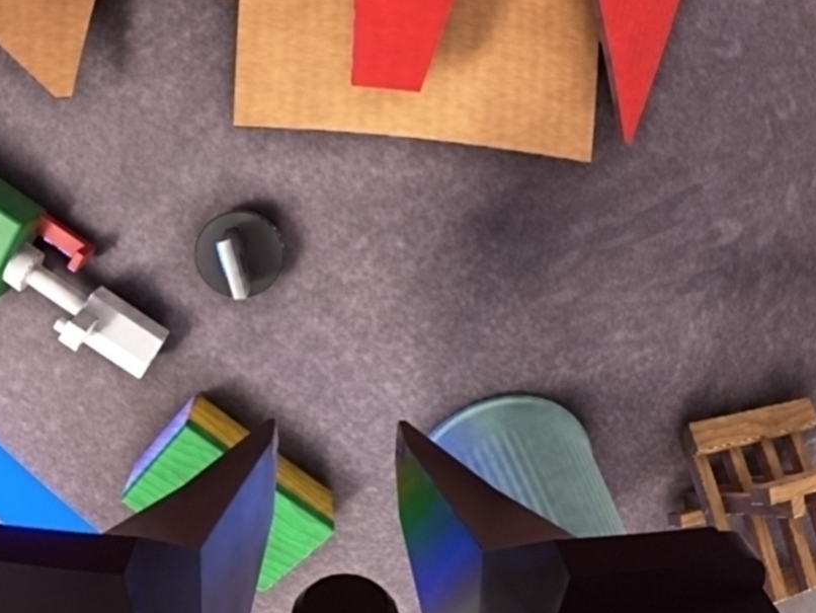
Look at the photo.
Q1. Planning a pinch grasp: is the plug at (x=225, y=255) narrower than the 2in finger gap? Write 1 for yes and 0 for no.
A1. 1

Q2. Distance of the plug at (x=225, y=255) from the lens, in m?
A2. 0.181m, roughly.

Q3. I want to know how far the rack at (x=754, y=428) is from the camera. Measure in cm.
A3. 23.4cm from the camera.

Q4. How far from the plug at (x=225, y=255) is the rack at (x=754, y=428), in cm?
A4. About 24.1cm.

